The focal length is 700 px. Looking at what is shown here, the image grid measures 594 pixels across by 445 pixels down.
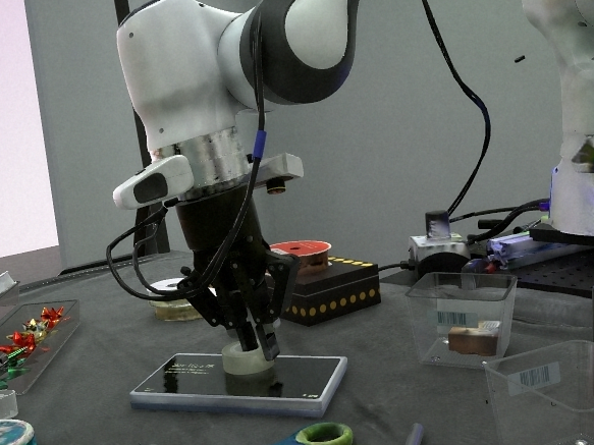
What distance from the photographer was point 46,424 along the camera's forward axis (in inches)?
26.33

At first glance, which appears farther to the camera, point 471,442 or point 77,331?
point 77,331

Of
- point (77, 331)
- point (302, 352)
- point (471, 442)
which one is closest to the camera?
point (471, 442)

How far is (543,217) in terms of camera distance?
1.076 metres

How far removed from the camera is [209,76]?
0.641m

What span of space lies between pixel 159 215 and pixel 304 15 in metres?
0.248

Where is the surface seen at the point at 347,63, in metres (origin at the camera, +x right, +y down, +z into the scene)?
(0.045, -0.139, 0.619)

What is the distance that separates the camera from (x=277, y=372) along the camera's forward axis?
2.317 feet

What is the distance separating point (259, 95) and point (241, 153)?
0.096 meters

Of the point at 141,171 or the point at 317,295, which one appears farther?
the point at 317,295

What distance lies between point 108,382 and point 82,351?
0.118 metres

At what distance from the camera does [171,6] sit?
627 millimetres

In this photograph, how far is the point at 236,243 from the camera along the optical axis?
674 millimetres

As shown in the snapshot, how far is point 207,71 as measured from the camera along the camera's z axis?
64.0cm

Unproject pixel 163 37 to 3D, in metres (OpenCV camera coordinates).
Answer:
(-0.118, -0.164, 0.622)

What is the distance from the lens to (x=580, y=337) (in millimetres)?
781

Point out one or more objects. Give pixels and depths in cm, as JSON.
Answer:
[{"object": "tape roll", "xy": [255, 360], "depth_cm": 69.4}, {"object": "clear box", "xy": [474, 322], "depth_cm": 69.5}]

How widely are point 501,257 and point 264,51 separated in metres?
0.582
